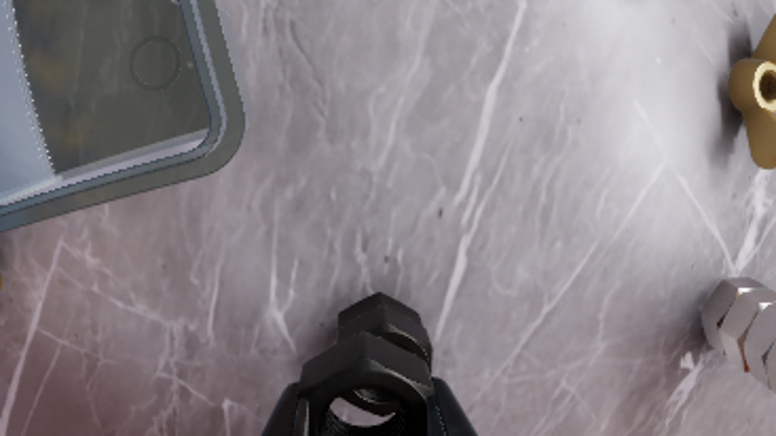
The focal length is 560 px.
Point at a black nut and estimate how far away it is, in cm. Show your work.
Position in the image: (347, 356)
Opposite edges: (296, 396), (426, 417)
Size in pixels = √((426 − 296)² + (417 − 396)²) = 132 px
Physical size ≈ 2.3 cm
Distance from the camera = focal length × physical size ÷ size in pixels = 560 × 2.3 ÷ 132 = 9.8 cm
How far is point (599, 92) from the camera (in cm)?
14.6
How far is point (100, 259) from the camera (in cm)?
15.0
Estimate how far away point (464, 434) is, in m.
0.079
